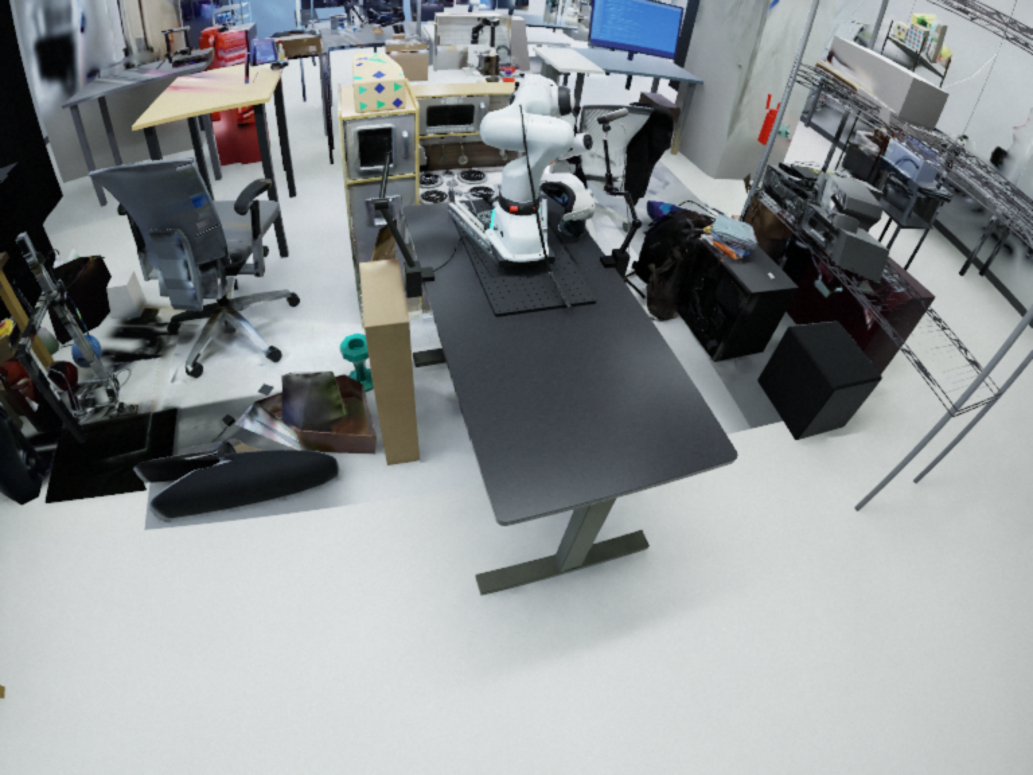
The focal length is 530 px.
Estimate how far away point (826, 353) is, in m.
2.008
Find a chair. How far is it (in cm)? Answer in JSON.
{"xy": [184, 250], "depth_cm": 164.2}
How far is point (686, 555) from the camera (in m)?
1.757
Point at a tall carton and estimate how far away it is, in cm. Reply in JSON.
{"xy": [385, 271], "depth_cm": 153.7}
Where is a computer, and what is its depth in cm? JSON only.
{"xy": [727, 316], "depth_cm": 234.5}
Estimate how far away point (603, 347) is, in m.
1.376
